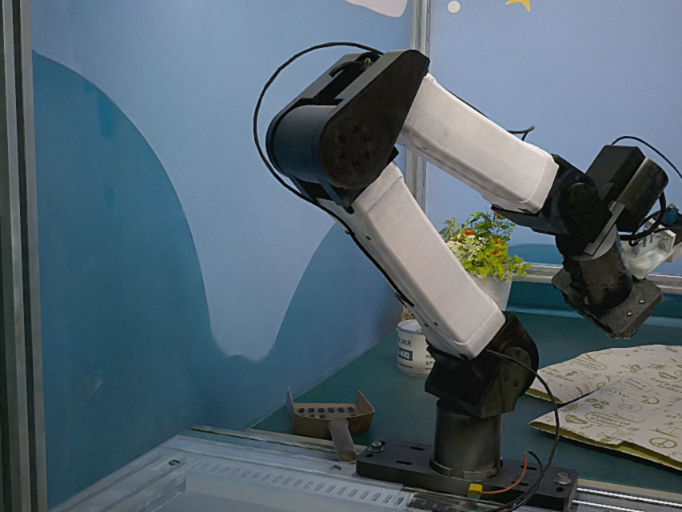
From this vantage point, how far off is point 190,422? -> 1013 mm
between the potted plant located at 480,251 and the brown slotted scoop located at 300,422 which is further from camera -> the potted plant
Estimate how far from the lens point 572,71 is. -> 1532 mm
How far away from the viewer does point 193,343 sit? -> 1006 mm
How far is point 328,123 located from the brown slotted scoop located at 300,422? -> 409 mm
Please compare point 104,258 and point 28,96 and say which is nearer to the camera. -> point 28,96
